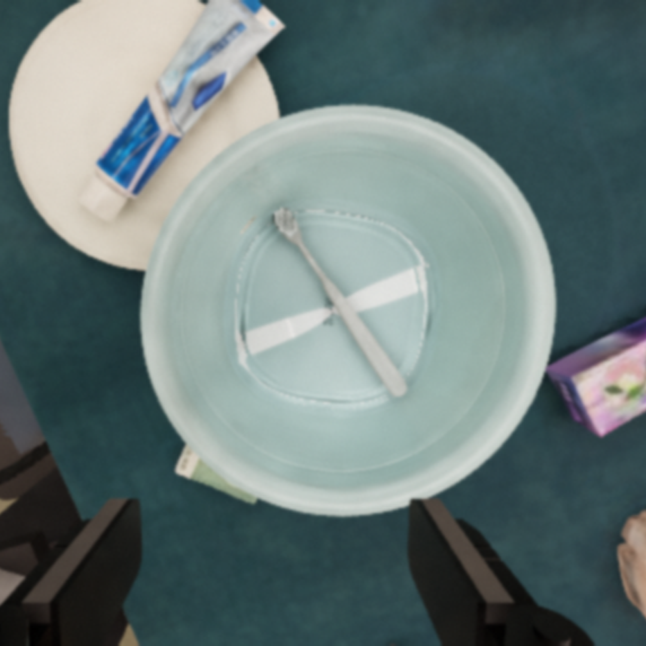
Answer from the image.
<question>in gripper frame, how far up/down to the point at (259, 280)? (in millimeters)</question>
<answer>Shift 72 mm up.</answer>
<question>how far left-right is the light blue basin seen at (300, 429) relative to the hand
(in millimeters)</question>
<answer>14 mm to the right, approximately.</answer>
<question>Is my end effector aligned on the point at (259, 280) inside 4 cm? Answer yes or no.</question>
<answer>No</answer>
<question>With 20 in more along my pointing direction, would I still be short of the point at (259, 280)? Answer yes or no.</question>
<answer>No</answer>
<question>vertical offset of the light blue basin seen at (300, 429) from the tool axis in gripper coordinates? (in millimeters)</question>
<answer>Move 49 mm down.</answer>
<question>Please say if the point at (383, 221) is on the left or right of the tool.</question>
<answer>Right, judging by the image.</answer>
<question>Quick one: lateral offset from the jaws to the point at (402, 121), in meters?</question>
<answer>Estimate: 0.071 m to the right.</answer>
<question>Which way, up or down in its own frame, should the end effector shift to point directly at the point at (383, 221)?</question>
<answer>You'd move up.</answer>
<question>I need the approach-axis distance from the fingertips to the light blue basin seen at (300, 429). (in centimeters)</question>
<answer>20.1 cm along the approach axis.</answer>
